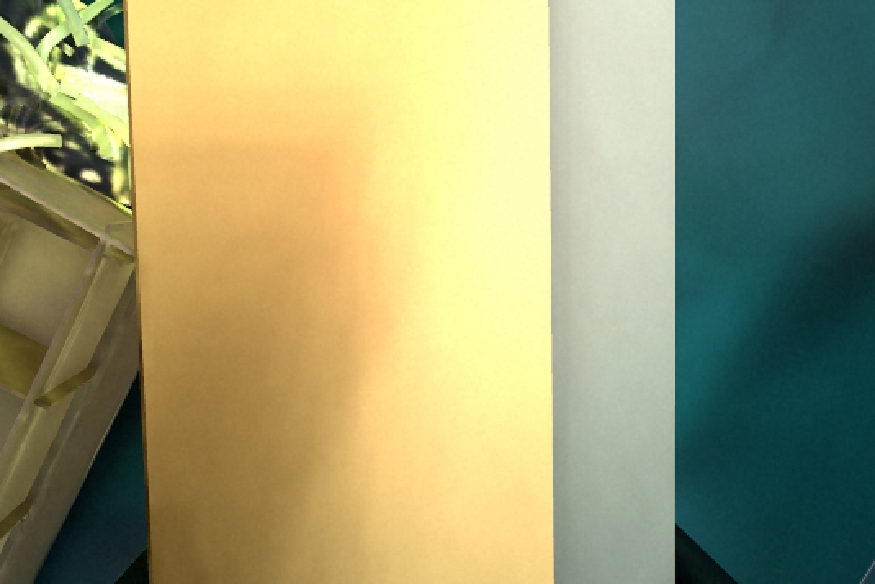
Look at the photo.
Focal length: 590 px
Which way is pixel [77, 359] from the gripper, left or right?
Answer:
Hmm, left.
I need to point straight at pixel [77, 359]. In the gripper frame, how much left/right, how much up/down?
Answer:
You'd move 17.0 cm to the left and 11.9 cm down.
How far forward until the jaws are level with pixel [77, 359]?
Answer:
About 18.5 cm, forward only.
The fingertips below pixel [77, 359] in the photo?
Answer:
Yes.
